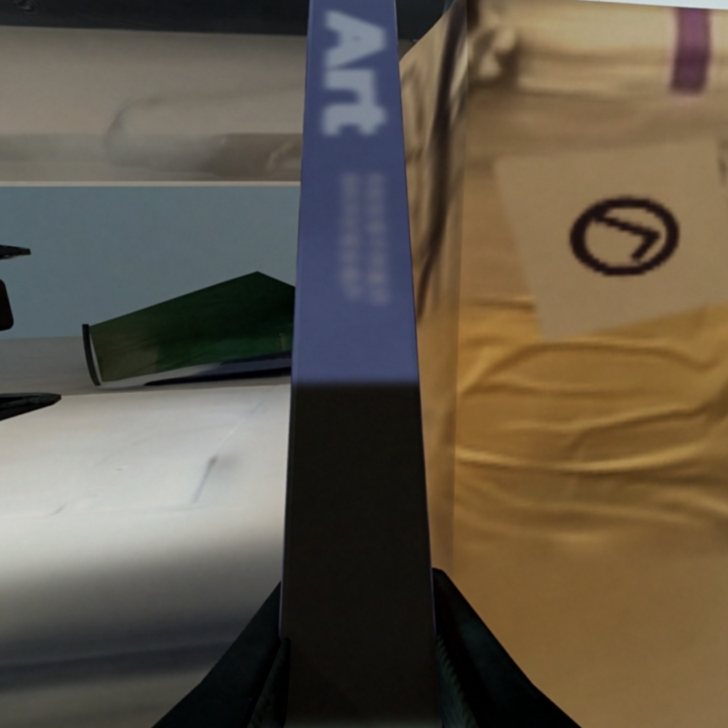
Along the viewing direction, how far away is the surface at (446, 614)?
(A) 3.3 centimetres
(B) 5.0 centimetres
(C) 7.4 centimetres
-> C
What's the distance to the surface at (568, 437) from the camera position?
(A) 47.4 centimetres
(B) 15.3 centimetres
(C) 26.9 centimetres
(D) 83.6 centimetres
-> B
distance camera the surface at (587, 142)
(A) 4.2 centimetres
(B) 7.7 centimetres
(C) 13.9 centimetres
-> C
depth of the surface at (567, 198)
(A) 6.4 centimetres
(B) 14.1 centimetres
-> B
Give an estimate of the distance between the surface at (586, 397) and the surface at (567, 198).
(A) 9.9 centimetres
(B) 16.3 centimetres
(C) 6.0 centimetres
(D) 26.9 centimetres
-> C
